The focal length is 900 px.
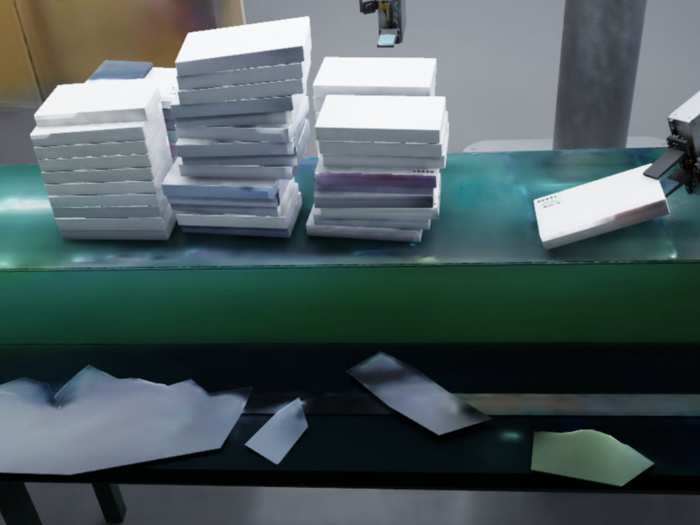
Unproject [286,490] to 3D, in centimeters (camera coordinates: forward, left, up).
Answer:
(203.9, 14.5, -51.7)

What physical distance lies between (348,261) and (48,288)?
50.3cm

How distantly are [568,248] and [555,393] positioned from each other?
0.326m

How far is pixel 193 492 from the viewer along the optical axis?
205.0 centimetres

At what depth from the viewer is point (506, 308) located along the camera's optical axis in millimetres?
1381

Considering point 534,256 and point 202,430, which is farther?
point 534,256

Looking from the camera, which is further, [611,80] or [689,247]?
[611,80]

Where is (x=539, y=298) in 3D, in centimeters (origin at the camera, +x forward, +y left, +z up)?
(139.6, -29.2, -5.5)

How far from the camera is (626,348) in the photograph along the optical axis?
129.9 cm

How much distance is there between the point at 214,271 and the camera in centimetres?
149.8

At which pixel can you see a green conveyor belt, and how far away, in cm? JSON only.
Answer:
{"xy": [332, 306], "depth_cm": 141.0}

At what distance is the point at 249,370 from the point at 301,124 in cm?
42.0

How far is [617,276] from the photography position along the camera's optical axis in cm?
142.5

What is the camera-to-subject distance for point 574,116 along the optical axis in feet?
6.222

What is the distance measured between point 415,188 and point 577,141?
0.619m

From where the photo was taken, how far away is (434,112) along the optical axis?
142.2 cm

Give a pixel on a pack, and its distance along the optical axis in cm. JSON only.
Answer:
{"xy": [616, 205], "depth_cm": 142.6}

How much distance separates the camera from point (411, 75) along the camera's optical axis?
4.939ft
